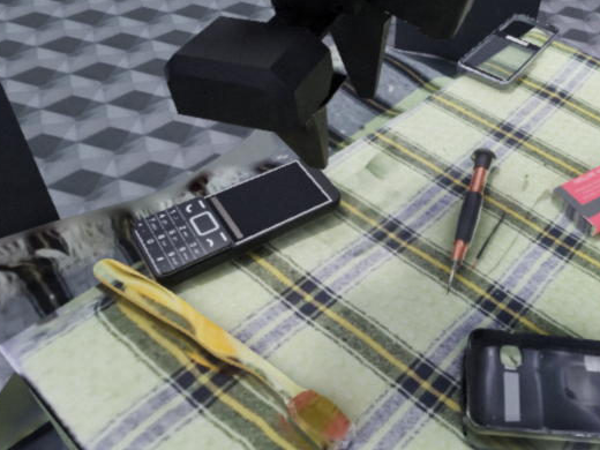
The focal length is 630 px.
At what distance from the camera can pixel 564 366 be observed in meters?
0.333

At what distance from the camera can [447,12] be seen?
0.261m

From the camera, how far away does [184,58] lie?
0.264 m

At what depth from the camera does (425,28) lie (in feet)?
0.890

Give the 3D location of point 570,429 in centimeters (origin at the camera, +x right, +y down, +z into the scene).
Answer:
(13.8, 10.4, 31.1)

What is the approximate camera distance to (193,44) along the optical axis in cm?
26.9

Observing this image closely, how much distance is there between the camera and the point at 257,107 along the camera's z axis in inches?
10.13

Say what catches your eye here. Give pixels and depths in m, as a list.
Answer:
- black keypad (200, 239): 0.395 m
- black phone back cover (504, 373): 0.334 m

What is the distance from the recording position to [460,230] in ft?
1.285

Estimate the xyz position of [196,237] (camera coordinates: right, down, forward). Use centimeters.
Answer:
(-5.5, 0.5, 39.6)

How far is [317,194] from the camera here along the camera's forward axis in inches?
16.42

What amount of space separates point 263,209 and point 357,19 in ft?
0.435
